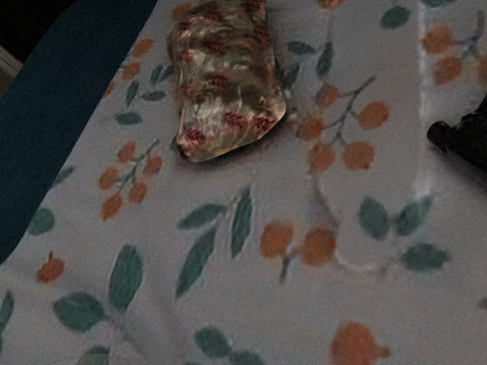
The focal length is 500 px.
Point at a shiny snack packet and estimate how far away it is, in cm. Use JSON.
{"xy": [225, 101], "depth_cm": 35.2}
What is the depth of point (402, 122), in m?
0.321
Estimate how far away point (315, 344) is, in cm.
26.6
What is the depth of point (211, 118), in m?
0.352
